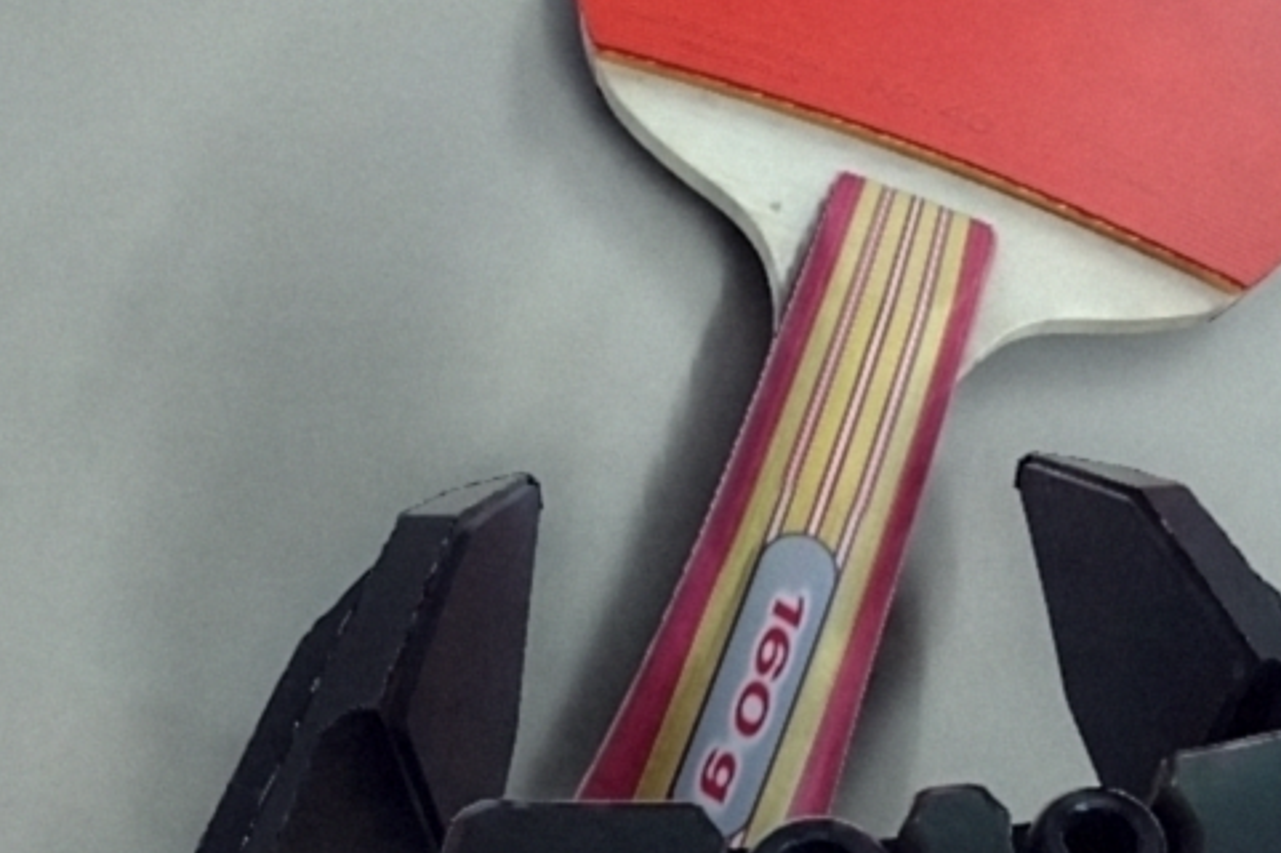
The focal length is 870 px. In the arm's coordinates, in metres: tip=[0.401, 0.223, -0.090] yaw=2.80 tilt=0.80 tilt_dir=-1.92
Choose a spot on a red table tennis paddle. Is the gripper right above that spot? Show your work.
Red table tennis paddle: pixel (1087, 3)
Where the gripper would land: (766, 503)
Offset right in the picture ≈ 0.062 m
Offset up in the picture ≈ 0.087 m
Picture right, in the arm's axes = (cos(yaw), sin(yaw)) = (cos(2.80), sin(2.80)) = (-0.942, 0.335)
Picture up, in the arm's axes = (-sin(yaw), cos(yaw)) = (-0.335, -0.942)
Move = offset right * picture right + offset up * picture up = 0.062 * (-0.942, 0.335) + 0.087 * (-0.335, -0.942) = (-0.088, -0.061) m
New position = tip + move = (0.401, 0.223) + (-0.088, -0.061) = (0.313, 0.162) m
Distance to move = sqrt((-0.088)^2 + (-0.061)^2) = 0.107 m
Lined up (within 0.02 m)? 0.107 >= 0.02, so no
